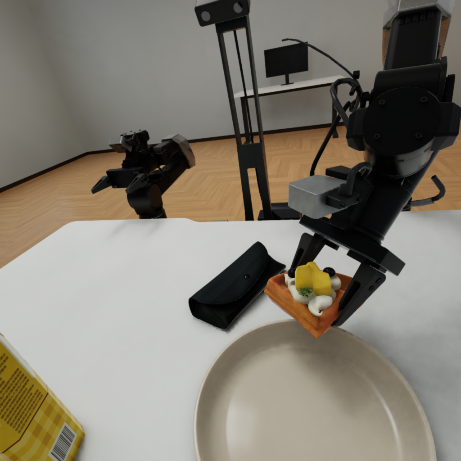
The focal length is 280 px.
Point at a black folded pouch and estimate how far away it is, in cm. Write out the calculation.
Pixel: (254, 272)
Endpoints: (201, 320), (267, 252)
Span in the image = sqrt((267 - 201)**2 + (320 - 252)**2) = 95 px
Physical span ~ 15.6 cm
Distance = focal length * physical span / span in the image = 280 * 15.6 / 95 = 46.0 cm
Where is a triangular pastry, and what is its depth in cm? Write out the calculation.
Pixel: (324, 292)
Endpoints: (290, 315), (330, 267)
Span in the image = sqrt((330 - 290)**2 + (315 - 267)**2) = 62 px
Physical span ~ 6.9 cm
Distance = focal length * physical span / span in the image = 280 * 6.9 / 62 = 31.2 cm
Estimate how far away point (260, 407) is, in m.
0.29
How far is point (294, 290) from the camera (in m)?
0.29
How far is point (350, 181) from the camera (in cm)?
21.9
